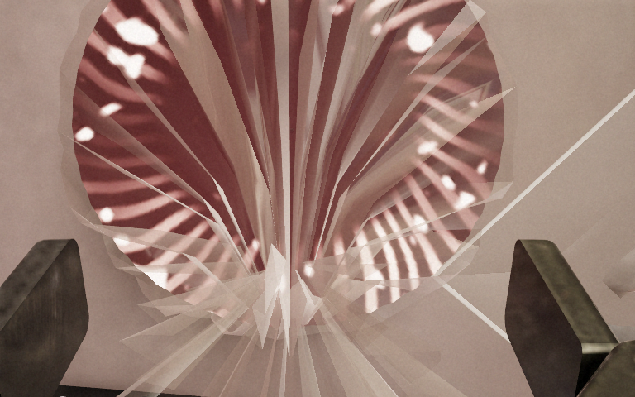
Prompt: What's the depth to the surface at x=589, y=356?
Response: Roughly 94 mm from the viewpoint.

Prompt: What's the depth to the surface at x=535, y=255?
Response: Roughly 120 mm from the viewpoint.

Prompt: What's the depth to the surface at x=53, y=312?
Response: Roughly 117 mm from the viewpoint.

